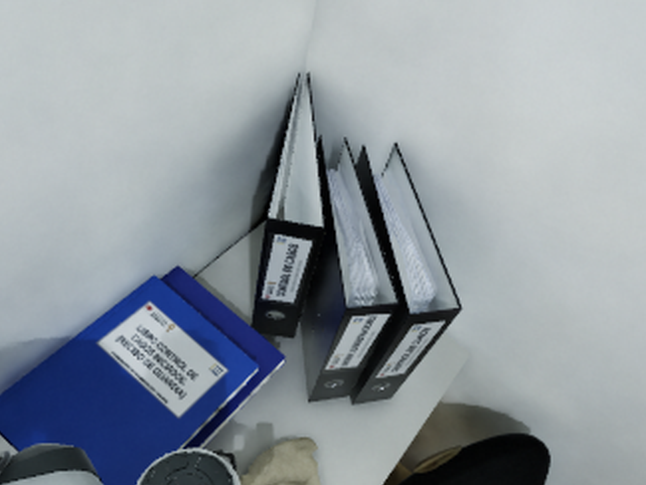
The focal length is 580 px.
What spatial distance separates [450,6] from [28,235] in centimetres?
54.6

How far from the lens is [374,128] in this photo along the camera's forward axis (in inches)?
34.87

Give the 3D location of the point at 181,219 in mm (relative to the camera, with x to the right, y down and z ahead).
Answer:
(-208, -34, 917)

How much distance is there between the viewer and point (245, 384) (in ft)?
2.907

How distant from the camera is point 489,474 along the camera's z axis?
0.958m

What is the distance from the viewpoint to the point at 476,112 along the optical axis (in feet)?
2.423

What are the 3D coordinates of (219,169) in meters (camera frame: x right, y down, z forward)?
(-0.150, -0.110, 0.909)

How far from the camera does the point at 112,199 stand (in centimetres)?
75.1

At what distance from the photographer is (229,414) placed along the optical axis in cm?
87.6

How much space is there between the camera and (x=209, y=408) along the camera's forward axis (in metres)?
0.844

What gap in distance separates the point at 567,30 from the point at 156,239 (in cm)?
63.0

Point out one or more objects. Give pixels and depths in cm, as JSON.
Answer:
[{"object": "black binder", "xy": [285, 263], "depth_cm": 83.2}]

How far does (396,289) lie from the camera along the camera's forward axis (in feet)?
2.419

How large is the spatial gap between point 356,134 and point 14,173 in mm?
488
